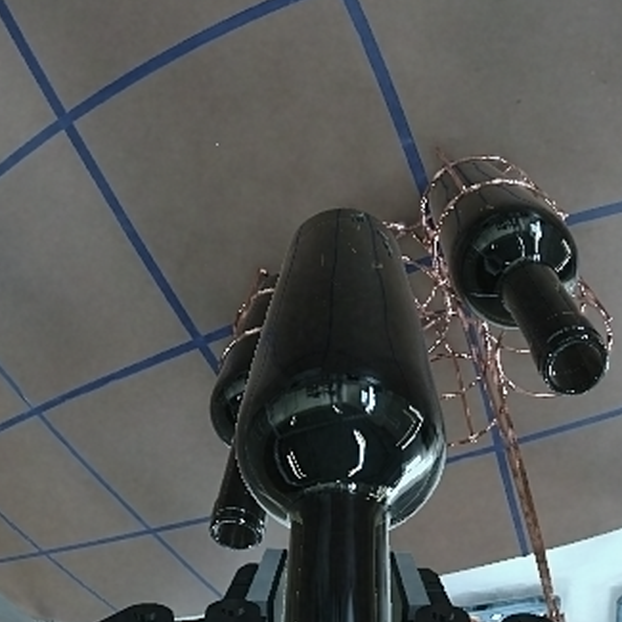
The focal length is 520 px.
The vector from the copper wire wine basket near x=446, y=289 to point x=557, y=178 has a length of 166mm.
Point x=25, y=399 is farther from the camera than the copper wire wine basket near x=446, y=289 by 220mm.
The distance of the black wine bottle near x=307, y=450 from point x=64, y=374 is about 464mm.
In camera coordinates, the black wine bottle near x=307, y=450 has a depth of 141mm.
Seen from the camera, point x=617, y=492 lies at a depth of 569mm.
The actual distance between point x=617, y=492 and point x=85, y=205 is close to 688mm.
Of the pair point x=603, y=540 and point x=557, y=178, the one farther out is point x=603, y=540.
From the lens, point x=578, y=152 is about 377mm away.
